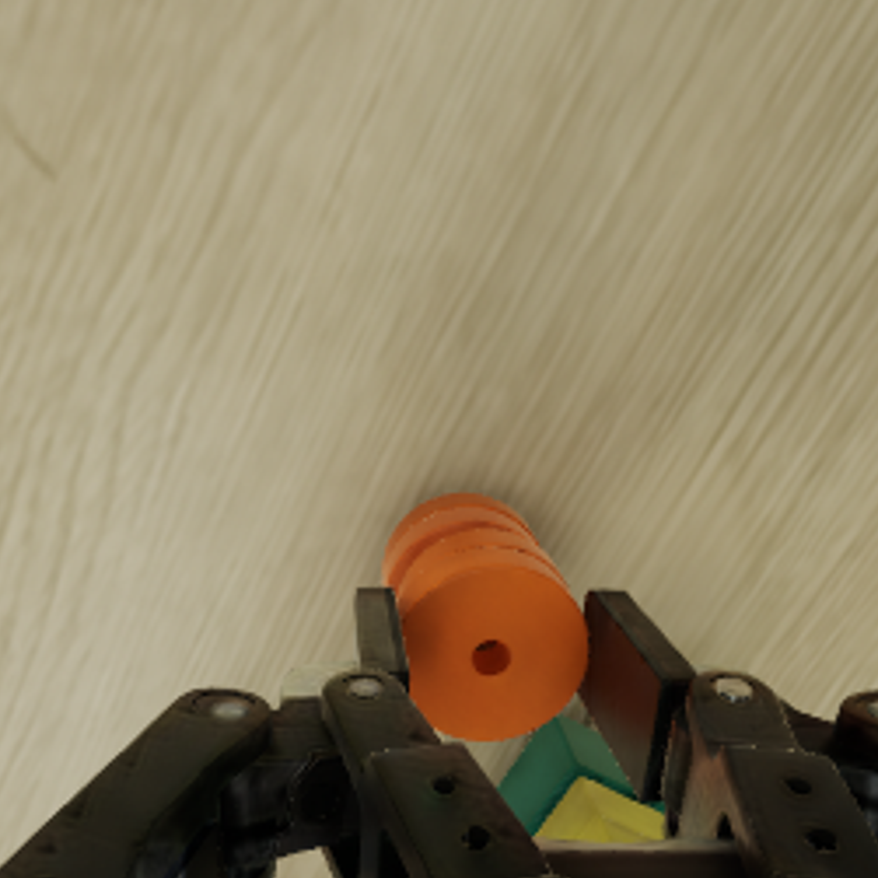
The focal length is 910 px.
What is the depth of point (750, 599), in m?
0.216
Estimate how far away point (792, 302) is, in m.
0.191
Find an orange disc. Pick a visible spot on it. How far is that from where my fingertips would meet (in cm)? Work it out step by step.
Where the fingertips would meet: at (485, 635), depth: about 17.1 cm
Orange disc: at (466, 683), depth: about 16.6 cm
Forward = object depth - fingertip depth = 16.6 - 17.1 = -0.5 cm
Right of the fingertips: about -0.4 cm
Down from the fingertips: about 0.8 cm
Distance = sqrt(forward^2 + right^2 + down^2) = sqrt((-0.5)^2 + (-0.4)^2 + 0.8^2) = 1.0 cm
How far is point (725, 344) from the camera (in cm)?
19.4
